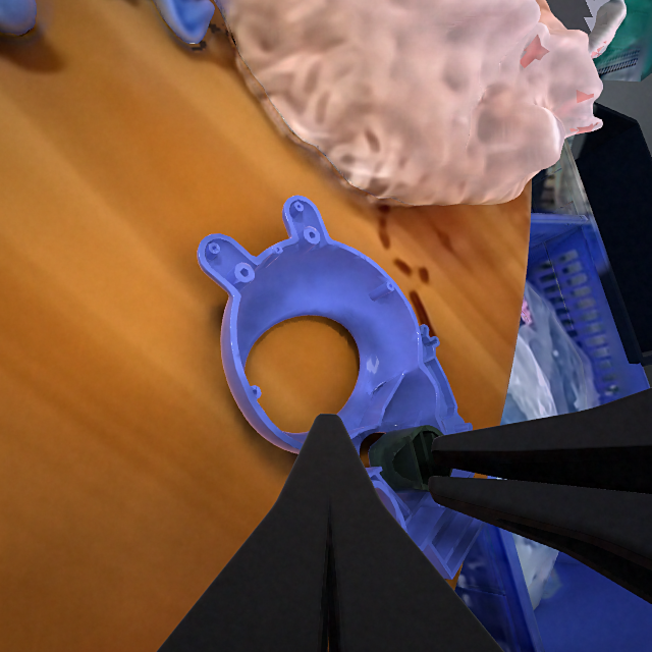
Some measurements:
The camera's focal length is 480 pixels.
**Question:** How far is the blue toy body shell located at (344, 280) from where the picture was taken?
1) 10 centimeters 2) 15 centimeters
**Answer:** 2) 15 centimeters

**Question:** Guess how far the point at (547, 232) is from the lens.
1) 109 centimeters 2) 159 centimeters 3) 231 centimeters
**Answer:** 1) 109 centimeters

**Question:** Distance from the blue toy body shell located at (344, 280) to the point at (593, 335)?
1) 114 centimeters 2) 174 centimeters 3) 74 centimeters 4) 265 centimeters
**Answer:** 1) 114 centimeters

